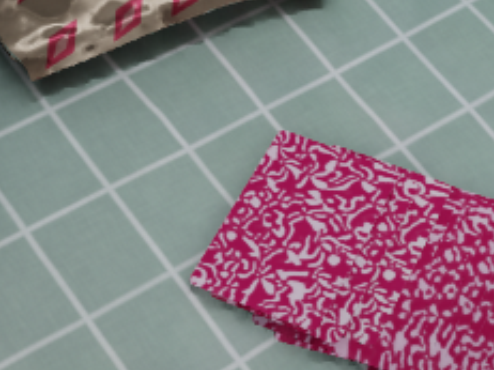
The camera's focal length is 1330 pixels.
How wide does the hand have to open to take the pink patterned rectangle at pixel 283,214? In m, please. Tell me briefly. Answer: Around 0.056 m across.
